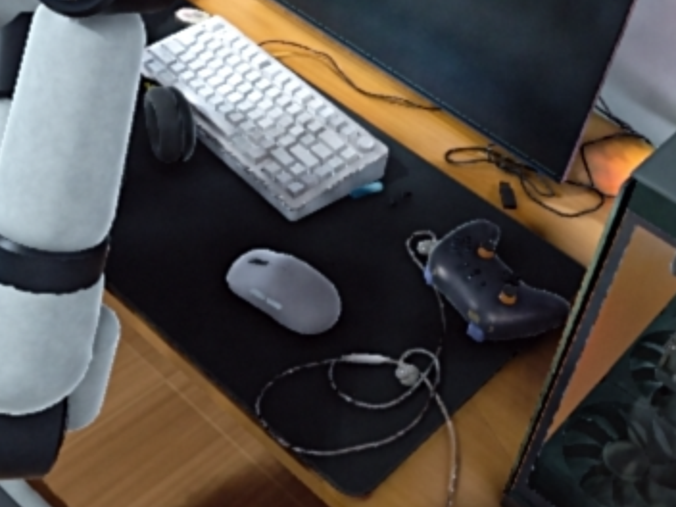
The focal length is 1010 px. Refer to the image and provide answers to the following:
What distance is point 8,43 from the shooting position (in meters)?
0.666

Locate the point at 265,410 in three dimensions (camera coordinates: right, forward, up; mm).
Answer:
(-61, 913, -134)

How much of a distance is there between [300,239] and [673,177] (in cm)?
51.5

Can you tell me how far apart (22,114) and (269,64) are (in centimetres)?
74.3

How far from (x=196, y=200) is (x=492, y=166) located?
0.356 metres

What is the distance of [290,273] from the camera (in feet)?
3.213

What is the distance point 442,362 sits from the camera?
0.974 metres

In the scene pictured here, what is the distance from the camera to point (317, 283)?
3.213 feet

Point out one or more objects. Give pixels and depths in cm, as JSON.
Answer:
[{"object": "white keyboard", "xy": [313, 150], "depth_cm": 111.8}, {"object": "computer mouse", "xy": [306, 302], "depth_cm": 96.6}]

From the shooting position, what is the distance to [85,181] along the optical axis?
512mm

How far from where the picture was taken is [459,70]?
1191 mm

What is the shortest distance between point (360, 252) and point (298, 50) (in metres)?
0.378

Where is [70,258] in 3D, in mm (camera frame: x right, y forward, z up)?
(-133, 528, -1)

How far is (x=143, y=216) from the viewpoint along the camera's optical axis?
3.489ft

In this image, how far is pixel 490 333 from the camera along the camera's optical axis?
3.224ft
